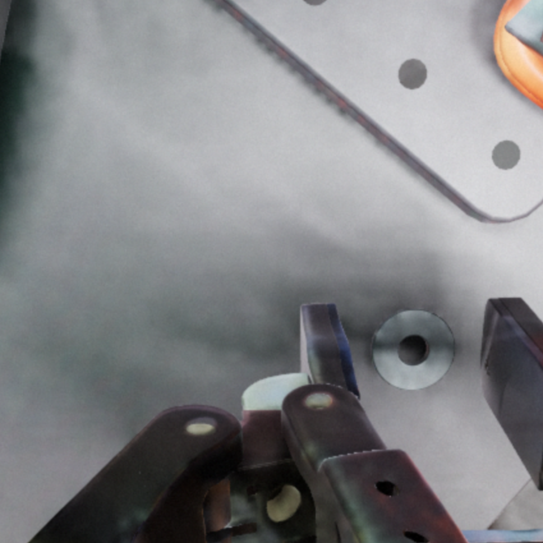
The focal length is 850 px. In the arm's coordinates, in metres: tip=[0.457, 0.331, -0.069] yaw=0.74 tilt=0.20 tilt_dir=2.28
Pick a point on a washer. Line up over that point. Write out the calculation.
Washer: pixel (440, 337)
Going straight down, the gripper lands at: (394, 328)
Offset right in the image ≈ 0.011 m
Offset up in the image ≈ -0.003 m
Image right, in the arm's axes = (cos(yaw), sin(yaw)) = (cos(0.74), sin(0.74)) = (0.738, 0.674)
Image up, in the arm's axes = (-sin(yaw), cos(yaw)) = (-0.674, 0.738)
Move = offset right × image right + offset up × image up = 0.011 × (0.738, 0.674) + (-0.003) × (-0.674, 0.738) = (0.010, 0.005) m
New position = tip + move = (0.457, 0.331) + (0.010, 0.005) = (0.467, 0.336) m
Distance to move = √(0.010² + 0.005²) = 0.011 m
Lined up before the move (within 0.02 m)? 0.011 < 0.02, so yes
